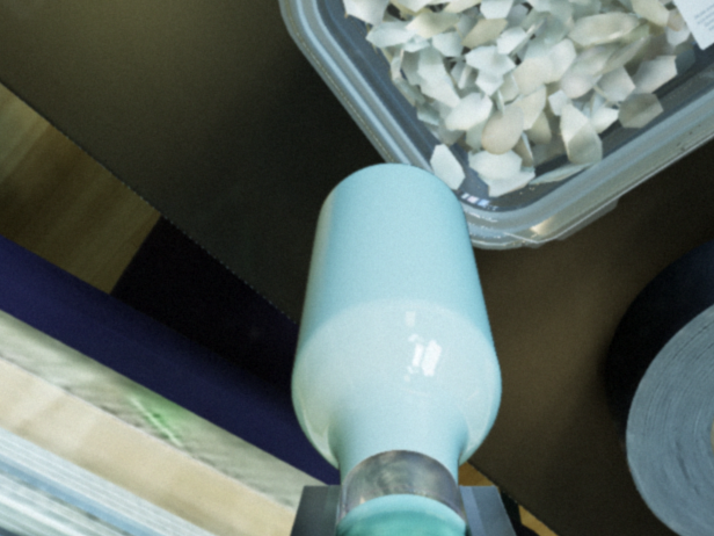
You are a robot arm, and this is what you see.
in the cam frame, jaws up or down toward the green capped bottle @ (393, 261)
up
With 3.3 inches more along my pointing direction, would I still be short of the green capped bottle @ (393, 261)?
nope
